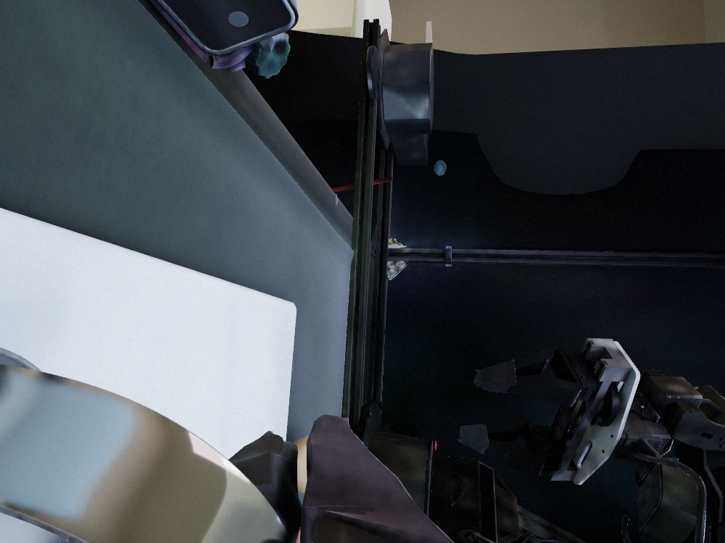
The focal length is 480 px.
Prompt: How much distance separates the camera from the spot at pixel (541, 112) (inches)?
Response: Approximately 33.5in

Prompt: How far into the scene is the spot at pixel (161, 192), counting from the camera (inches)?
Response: Approximately 8.0in

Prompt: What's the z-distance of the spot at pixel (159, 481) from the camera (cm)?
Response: Approximately 4.4cm

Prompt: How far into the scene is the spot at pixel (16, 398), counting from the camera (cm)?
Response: Approximately 4.6cm

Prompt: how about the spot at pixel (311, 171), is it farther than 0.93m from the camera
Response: No

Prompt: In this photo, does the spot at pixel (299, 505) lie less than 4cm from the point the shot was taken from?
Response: No

